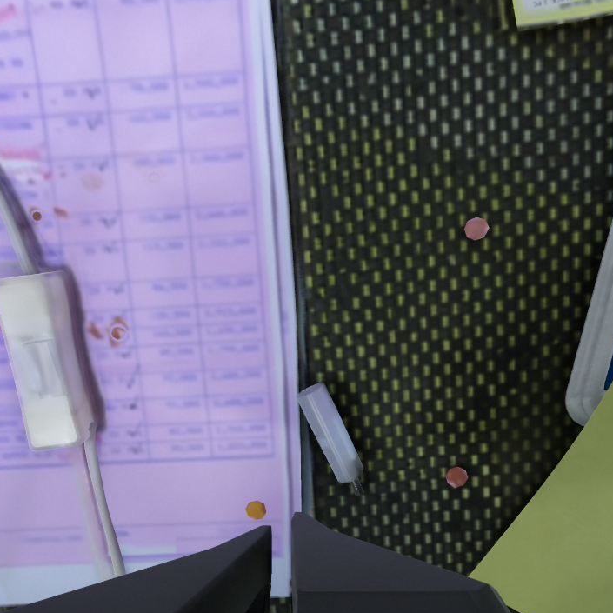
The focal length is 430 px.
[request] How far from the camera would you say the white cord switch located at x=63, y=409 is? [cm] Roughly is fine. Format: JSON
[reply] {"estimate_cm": 15}
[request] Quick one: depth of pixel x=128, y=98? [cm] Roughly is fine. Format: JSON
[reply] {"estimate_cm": 15}
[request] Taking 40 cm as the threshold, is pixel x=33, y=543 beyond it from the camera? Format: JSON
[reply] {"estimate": false}
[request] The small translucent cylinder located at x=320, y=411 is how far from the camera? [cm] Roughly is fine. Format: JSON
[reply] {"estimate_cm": 15}
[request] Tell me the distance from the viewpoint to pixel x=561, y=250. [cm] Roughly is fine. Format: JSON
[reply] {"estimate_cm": 15}
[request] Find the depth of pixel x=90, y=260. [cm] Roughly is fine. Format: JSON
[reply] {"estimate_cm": 15}
